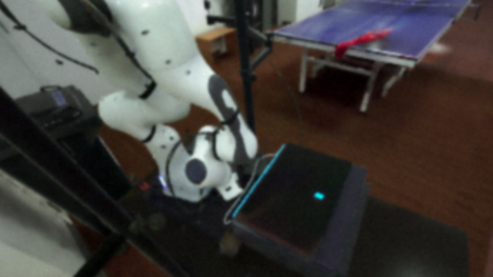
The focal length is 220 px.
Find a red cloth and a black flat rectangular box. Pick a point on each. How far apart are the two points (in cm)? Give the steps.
Red cloth: at (339, 50), depth ≈ 208.9 cm
Black flat rectangular box: at (312, 192), depth ≈ 65.1 cm
Gap in the image plane ≈ 136.8 cm
Depth gap = 208.9 − 65.1 = 143.8 cm
Total distance = √(gap in the image plane² + depth gap²) = √(136.8² + 143.8²) = 198.5 cm
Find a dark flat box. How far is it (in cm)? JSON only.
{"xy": [290, 262], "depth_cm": 56.3}
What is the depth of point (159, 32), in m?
0.36
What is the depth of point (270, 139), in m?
2.37
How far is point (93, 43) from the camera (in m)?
0.45
